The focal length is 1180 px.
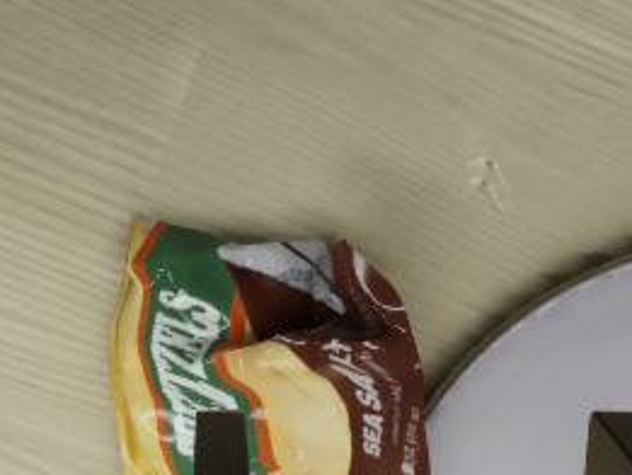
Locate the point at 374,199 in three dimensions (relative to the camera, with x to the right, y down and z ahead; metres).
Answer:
(0.021, -0.014, 0.442)

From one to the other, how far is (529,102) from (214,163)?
117 mm

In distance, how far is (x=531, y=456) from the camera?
481 millimetres

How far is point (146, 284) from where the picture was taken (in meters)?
0.420

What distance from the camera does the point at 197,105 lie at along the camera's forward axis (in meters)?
0.421

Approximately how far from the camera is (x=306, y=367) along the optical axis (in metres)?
0.413

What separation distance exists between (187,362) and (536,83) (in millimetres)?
162

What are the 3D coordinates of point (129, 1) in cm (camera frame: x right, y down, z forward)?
(-6.5, -8.2, 40.6)

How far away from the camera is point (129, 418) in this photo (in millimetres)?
440

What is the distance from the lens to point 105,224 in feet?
1.407

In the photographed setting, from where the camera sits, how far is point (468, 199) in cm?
44.8

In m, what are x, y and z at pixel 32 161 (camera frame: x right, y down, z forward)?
(-0.102, -0.028, 0.418)

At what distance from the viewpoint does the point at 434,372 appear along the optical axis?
18.40 inches

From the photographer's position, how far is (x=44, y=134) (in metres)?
0.415

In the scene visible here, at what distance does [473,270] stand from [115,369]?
0.142 meters

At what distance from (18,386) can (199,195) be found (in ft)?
0.336

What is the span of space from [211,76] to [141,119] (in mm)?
30

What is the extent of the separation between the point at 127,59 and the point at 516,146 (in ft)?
0.483
